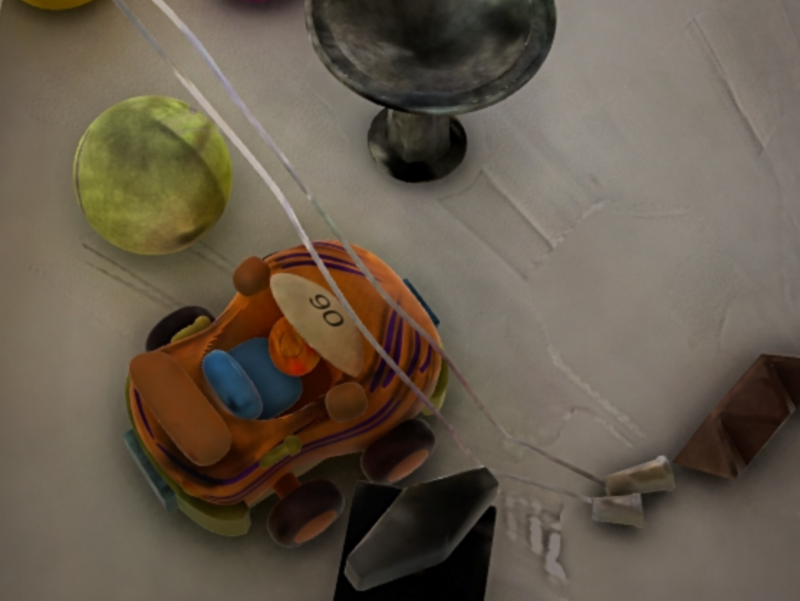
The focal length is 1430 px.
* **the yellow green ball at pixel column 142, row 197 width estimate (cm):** 6
